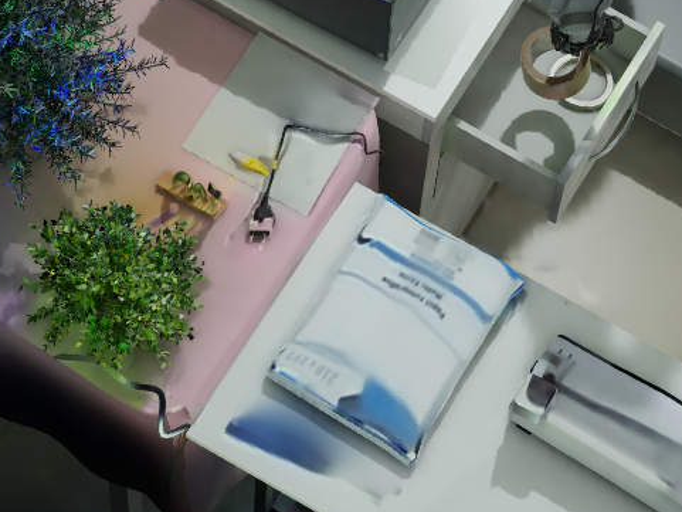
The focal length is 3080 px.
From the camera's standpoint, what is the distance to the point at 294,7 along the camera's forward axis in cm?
452.6

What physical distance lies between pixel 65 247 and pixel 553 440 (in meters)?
0.729

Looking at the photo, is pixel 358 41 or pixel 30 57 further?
pixel 358 41

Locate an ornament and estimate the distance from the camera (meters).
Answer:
(180, 189), 4.427 meters

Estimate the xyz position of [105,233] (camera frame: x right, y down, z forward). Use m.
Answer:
(-0.329, -0.032, 4.303)

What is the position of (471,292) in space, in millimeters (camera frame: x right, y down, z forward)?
(185, 52, 4371)

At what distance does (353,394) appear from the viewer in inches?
169.69

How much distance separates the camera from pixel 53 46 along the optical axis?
424.0 cm

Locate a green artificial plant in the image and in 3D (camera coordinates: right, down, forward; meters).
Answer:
(111, 264), at (-0.321, 0.012, 4.299)

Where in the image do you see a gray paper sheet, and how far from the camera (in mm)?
(287, 75), 4517 mm

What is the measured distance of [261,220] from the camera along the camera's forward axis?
440.5 centimetres

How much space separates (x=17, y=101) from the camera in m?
4.277

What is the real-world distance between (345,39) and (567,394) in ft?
2.130

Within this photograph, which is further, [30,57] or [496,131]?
[496,131]

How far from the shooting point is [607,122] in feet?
15.174

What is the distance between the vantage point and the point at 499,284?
4376 millimetres

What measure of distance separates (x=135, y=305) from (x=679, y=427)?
0.775m

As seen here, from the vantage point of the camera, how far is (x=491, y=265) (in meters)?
4.385

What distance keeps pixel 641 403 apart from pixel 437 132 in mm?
561

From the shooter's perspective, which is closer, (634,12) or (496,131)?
(496,131)

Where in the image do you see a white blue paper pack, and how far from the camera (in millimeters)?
(401,348), 4336 millimeters

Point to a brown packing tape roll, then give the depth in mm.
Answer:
[546, 88], 4587 mm
